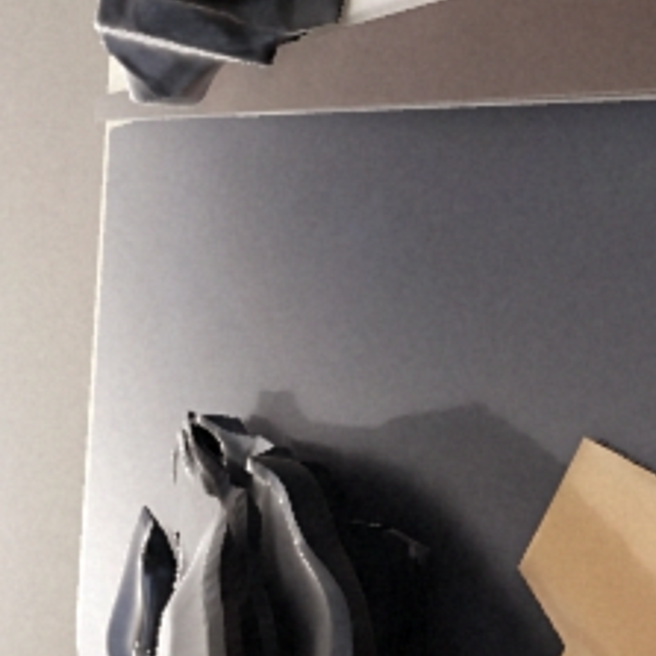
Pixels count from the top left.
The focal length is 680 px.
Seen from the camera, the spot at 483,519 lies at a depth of 0.26 metres.
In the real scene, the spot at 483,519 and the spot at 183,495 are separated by 0.22 metres, point to point.
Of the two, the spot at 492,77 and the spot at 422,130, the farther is the spot at 422,130.
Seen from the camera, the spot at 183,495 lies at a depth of 0.42 metres.
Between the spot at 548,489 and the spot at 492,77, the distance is 0.13 metres.
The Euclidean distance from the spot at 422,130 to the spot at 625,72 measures 0.10 metres.
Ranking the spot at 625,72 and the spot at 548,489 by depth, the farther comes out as the spot at 548,489.
